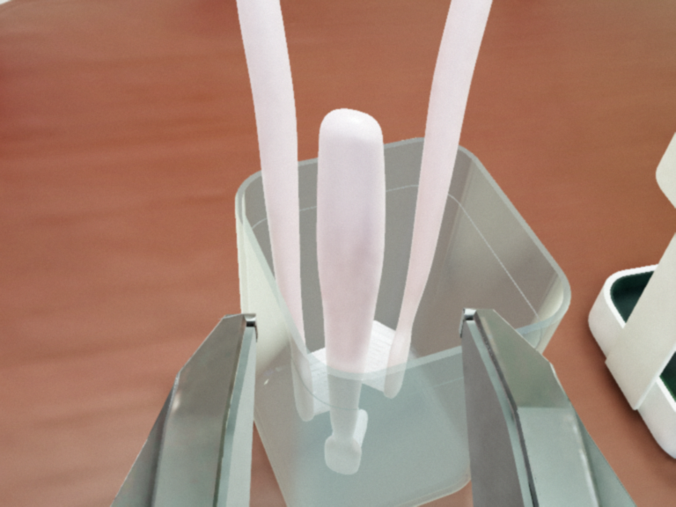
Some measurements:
Along the approach axis only, how far from the fingertips to the toothbrush at x=353, y=257 (centimetres)?
1.5
Is the surface at x=564, y=248 left or right of the robot hand?
right
Please estimate how far the surface at x=47, y=310 lies ahead of the gripper tips along its pointing axis. Answer in centimetres.
12.6
How far into the scene is the surface at x=491, y=110, counting from the camera (centimetres)?
42.6
Should the TCP slide left or right to align with the surface at x=47, y=310?
left
Is the surface at x=491, y=110 right of the gripper or left of it?
right
Say the depth of the surface at x=564, y=248. Answer in centimetres.
36.3
What is the lateral distance, with direction, from the gripper tips to the toothbrush at x=353, y=257 (centimetres)? Count left as positive.
0.2
